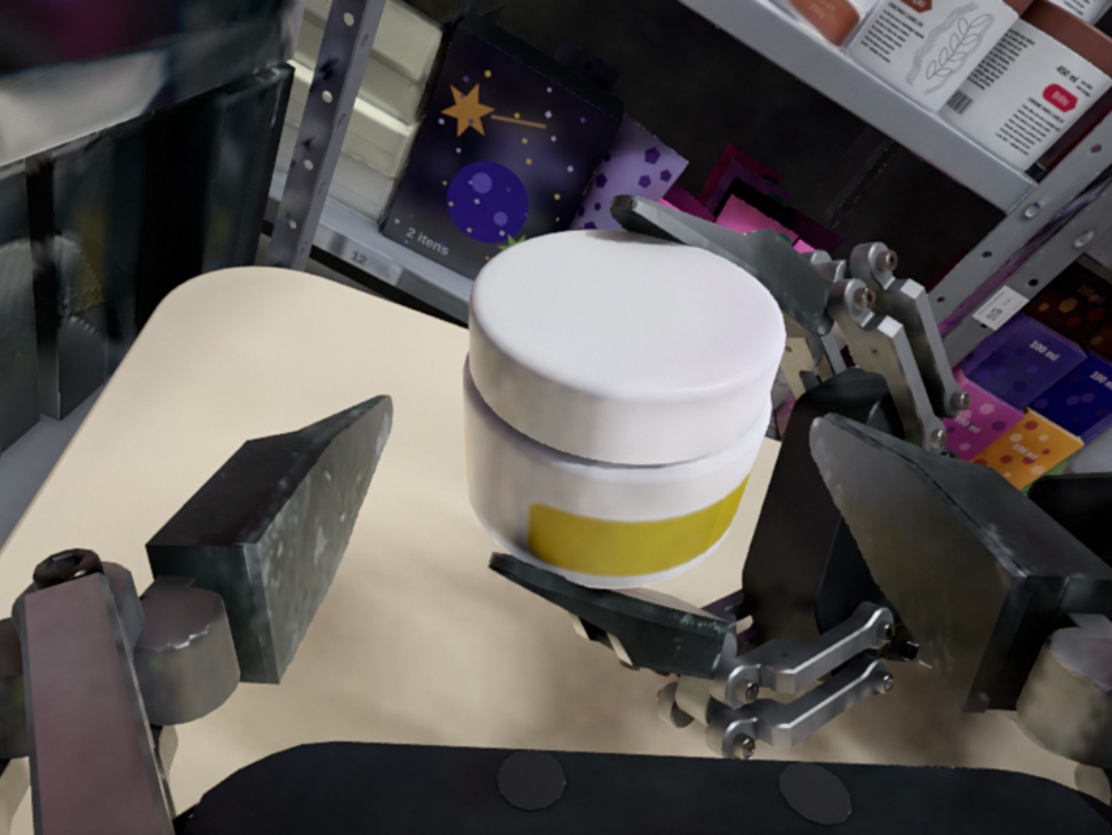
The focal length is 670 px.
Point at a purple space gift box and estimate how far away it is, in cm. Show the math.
Pixel: (528, 115)
Endpoints: (443, 266), (548, 54)
Size in pixels = √((548 − 443)² + (266 − 54)²) = 237 px
Real size ≈ 23.1 cm
Depth = focal length × real size / size in pixels = 670 × 23.1 / 237 = 65.3 cm
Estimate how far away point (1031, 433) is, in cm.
69.5
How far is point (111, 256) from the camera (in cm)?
37.8
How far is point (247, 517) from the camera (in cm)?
7.9
